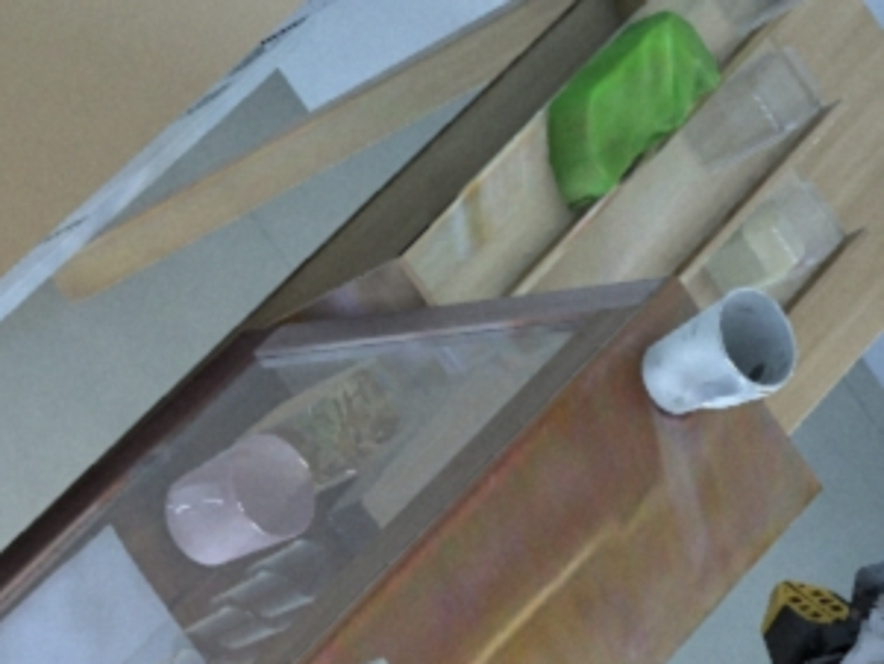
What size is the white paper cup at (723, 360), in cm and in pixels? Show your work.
Physical size ≈ 10.9 cm
Edges: (660, 405), (785, 317)
Size in pixels = √((785 - 660)² + (405 - 317)²) = 153 px
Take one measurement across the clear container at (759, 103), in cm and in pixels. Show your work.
Physical size ≈ 11.7 cm
Edges: (690, 150), (810, 70)
Size in pixels = √((810 - 690)² + (150 - 70)²) = 144 px
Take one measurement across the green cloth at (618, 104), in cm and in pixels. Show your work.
Physical size ≈ 8.2 cm
Edges: (584, 67), (654, 143)
Size in pixels = √((654 - 584)² + (143 - 67)²) = 103 px
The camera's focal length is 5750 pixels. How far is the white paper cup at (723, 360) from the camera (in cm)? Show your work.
Distance = focal length × physical size / size in pixels = 5750 × 10.9 / 153 = 409.6 cm
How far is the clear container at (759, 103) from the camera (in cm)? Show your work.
Distance = focal length × physical size / size in pixels = 5750 × 11.7 / 144 = 467.2 cm
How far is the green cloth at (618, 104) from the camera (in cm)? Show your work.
Distance = focal length × physical size / size in pixels = 5750 × 8.2 / 103 = 457.8 cm
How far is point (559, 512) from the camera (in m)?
4.07
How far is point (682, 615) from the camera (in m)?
4.11
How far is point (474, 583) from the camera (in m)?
4.00
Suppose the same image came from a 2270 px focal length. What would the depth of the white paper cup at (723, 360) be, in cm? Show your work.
Distance = focal length × physical size / size in pixels = 2270 × 10.9 / 153 = 161.7 cm
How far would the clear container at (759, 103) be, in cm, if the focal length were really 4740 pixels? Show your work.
Distance = focal length × physical size / size in pixels = 4740 × 11.7 / 144 = 385.1 cm
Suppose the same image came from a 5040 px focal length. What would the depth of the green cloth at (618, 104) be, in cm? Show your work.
Distance = focal length × physical size / size in pixels = 5040 × 8.2 / 103 = 401.2 cm
